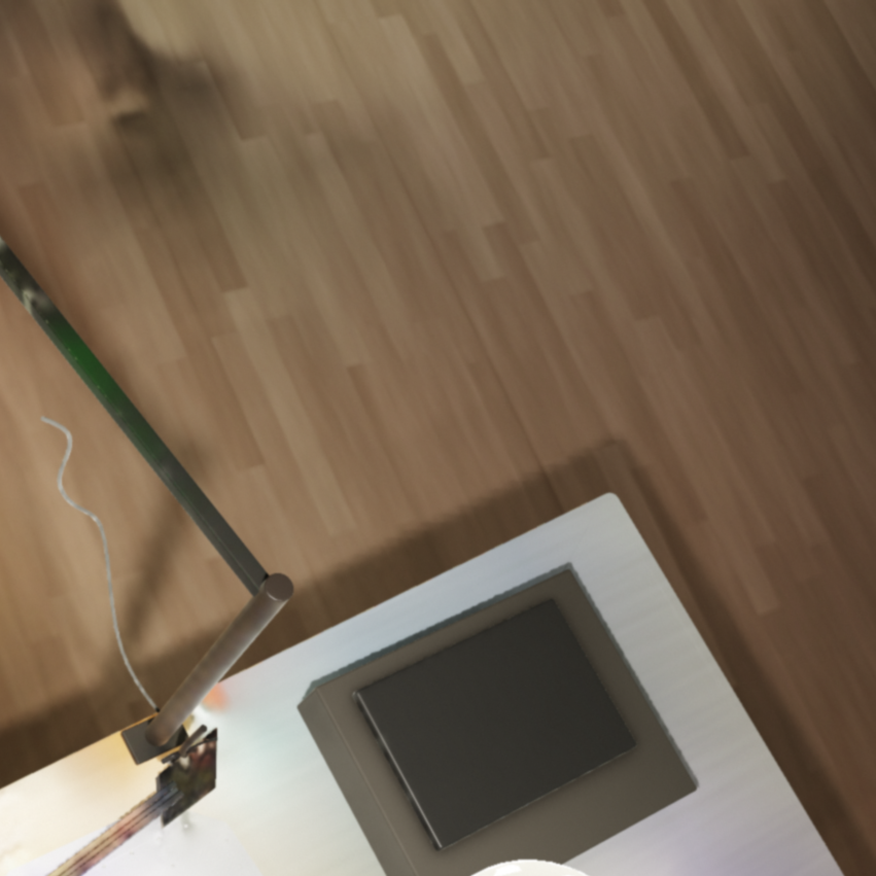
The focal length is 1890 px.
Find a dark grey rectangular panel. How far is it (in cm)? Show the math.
Position in the image: (435, 727)
Endpoints: (454, 644), (536, 799)
Size in pixels = sqrt((536 - 454)^2 + (799 - 644)^2) = 175 px
Physical size ≈ 23.4 cm
Distance = focal length * physical size / size in pixels = 1890 * 23.4 / 175 = 252.7 cm
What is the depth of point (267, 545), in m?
3.638
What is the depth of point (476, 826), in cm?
247.5
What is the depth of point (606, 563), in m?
2.824
